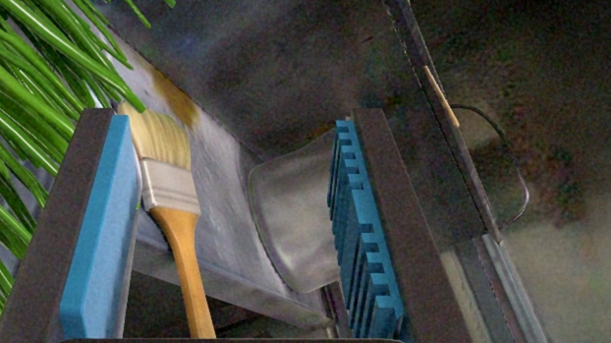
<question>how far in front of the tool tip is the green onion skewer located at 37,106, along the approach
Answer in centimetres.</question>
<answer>5.3 centimetres.</answer>
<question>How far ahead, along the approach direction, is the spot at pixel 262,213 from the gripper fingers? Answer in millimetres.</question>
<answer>296 millimetres.</answer>
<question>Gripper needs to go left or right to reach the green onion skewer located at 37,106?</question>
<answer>Left.</answer>
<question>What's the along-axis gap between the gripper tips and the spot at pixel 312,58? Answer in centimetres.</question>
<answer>34.6 centimetres.</answer>
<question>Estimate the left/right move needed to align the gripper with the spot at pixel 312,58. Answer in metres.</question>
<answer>0.063 metres to the right.</answer>
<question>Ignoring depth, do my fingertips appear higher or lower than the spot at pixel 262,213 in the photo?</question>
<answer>Higher.</answer>
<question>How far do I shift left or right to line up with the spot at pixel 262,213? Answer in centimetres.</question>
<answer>2.4 centimetres to the right.</answer>
